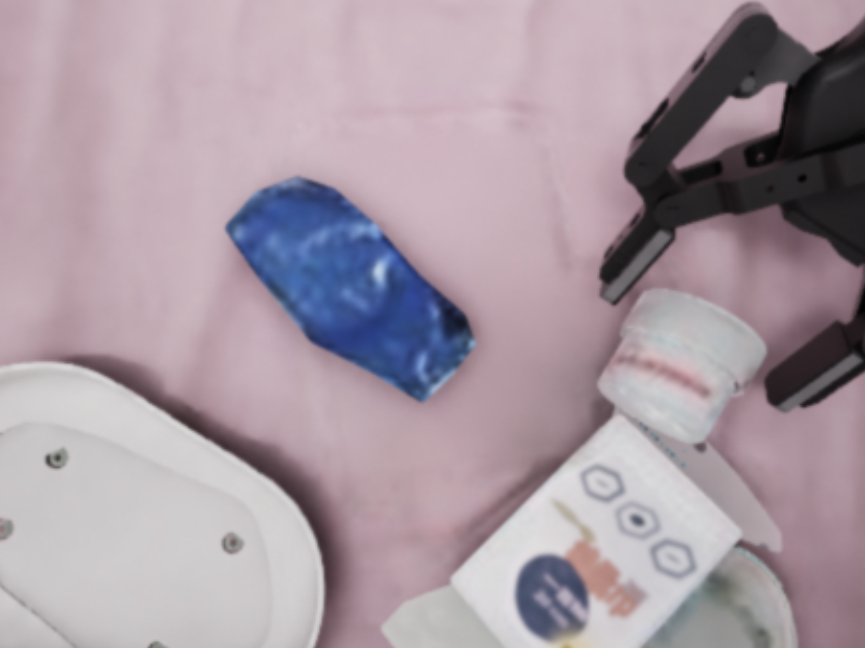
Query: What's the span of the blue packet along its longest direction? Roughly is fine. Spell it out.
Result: eleven centimetres
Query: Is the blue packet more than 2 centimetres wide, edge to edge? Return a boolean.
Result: true
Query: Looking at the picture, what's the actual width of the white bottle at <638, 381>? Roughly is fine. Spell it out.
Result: five centimetres
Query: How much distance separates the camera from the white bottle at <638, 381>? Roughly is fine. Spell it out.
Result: twenty-four centimetres
